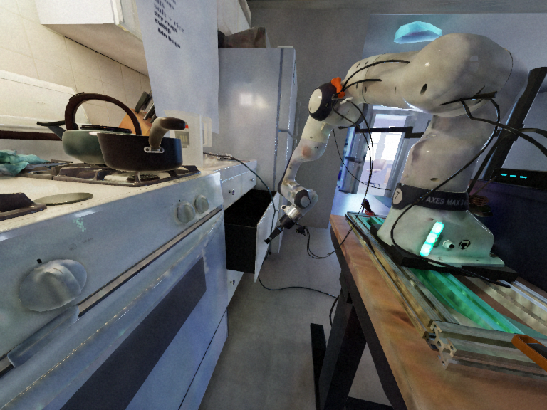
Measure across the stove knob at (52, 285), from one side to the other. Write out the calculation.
Actual size ≈ 5.6 cm
Opposite edges: (42, 264), (62, 305)
Size in the image = sqrt((62 - 42)^2 + (305 - 264)^2) = 46 px
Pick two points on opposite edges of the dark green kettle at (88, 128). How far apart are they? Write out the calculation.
Actual size ≈ 21.0 cm
Opposite edges: (63, 148), (122, 103)
Size in the image = sqrt((122 - 63)^2 + (148 - 103)^2) = 74 px
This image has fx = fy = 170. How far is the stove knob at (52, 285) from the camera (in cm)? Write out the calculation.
Distance = focal length * actual size / size in the image = 170 * 5.6 / 46 = 20.7 cm
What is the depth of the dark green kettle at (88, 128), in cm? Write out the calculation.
Distance = focal length * actual size / size in the image = 170 * 21.0 / 74 = 48.2 cm
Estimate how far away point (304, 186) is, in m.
2.30
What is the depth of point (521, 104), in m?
0.54
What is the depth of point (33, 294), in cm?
19.3
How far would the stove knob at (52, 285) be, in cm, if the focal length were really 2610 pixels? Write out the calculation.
Distance = focal length * actual size / size in the image = 2610 * 5.6 / 46 = 317.7 cm
